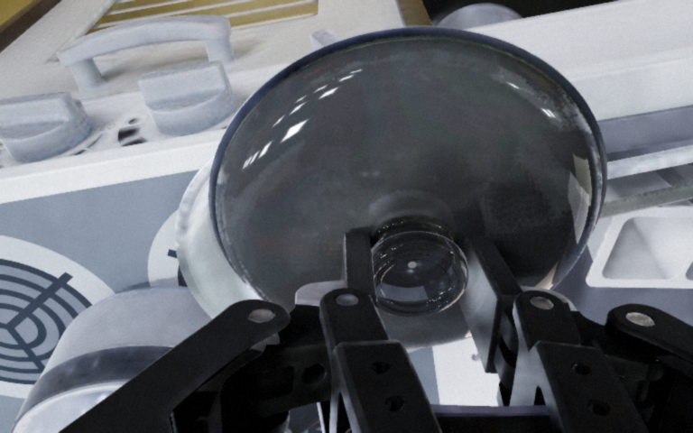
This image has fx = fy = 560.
Input: Looking at the image, is the hob knob at <53, 130> situated on the gripper's left or right?
Output: left
Input: How far off is the hob knob at <53, 130> from whoever took this picture? No need to be exact.
Output: 25 cm
